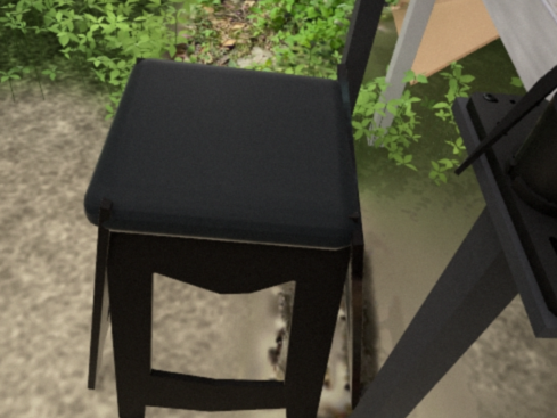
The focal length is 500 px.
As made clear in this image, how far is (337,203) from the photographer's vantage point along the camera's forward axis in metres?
0.563

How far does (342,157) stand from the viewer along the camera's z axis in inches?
24.22

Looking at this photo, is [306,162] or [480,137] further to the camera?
[306,162]

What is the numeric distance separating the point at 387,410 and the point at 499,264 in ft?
1.053

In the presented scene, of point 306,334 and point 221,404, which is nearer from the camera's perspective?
point 306,334

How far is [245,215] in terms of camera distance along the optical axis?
54.4 centimetres

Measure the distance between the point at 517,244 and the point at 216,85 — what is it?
475mm

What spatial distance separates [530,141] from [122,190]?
0.399m

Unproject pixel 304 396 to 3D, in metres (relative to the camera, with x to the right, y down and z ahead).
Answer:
(0.041, 0.296, 0.781)

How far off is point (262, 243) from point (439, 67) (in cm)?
93.1

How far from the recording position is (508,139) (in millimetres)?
363

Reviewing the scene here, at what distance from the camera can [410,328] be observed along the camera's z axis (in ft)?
1.732

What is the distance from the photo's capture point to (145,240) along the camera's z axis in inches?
22.68

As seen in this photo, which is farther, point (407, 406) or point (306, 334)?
point (306, 334)

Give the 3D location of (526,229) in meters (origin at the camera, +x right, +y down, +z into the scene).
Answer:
(0.154, 0.013, 0.306)

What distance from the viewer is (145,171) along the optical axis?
0.562m

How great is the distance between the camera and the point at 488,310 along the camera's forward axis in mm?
427

